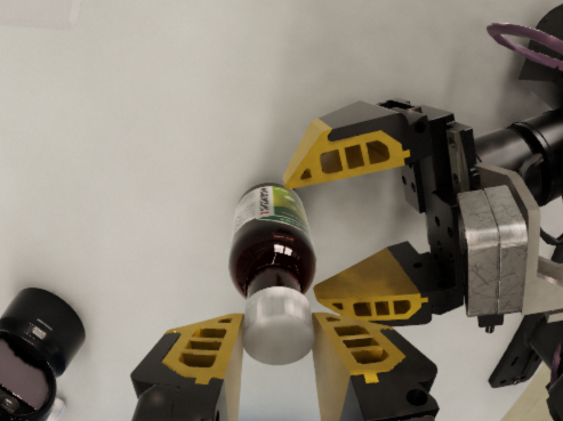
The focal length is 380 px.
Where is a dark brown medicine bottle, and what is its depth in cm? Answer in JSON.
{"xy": [259, 259], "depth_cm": 17.6}
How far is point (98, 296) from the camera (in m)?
0.29
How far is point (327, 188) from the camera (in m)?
0.26
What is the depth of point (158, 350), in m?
0.10
